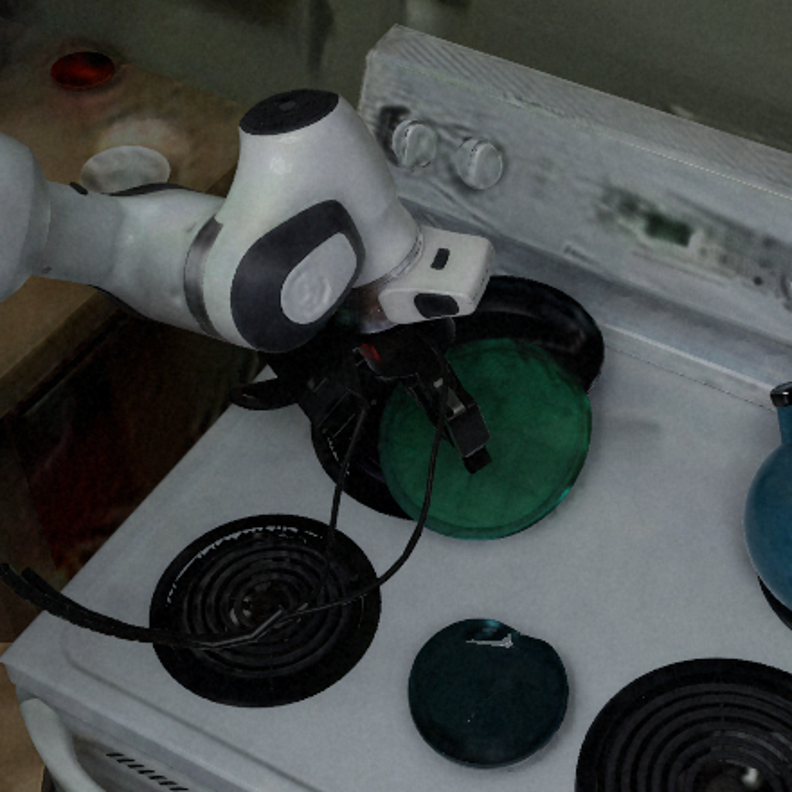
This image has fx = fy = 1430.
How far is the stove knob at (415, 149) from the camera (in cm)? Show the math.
Actual size ~ 5.0 cm
Edges: (415, 119), (415, 169)
Size in the image = 169 - 119 = 50 px
Depth = focal length * actual size / size in the image = 1430 * 5.0 / 50 = 143.0 cm
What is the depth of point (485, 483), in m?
1.270
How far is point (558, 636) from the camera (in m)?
1.195
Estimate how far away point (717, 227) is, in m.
1.263
